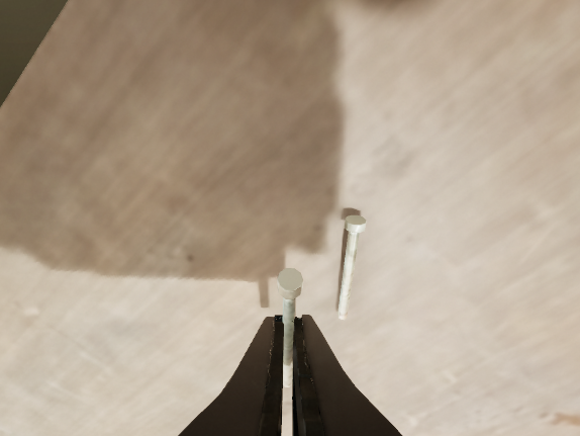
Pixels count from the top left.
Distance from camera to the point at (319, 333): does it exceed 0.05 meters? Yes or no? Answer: Yes
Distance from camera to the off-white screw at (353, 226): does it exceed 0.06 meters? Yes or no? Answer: Yes
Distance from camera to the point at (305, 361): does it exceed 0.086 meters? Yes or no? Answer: No
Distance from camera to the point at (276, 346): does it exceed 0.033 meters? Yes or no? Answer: Yes
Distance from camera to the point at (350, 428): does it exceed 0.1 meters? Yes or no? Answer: No
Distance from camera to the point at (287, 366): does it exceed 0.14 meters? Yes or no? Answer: No
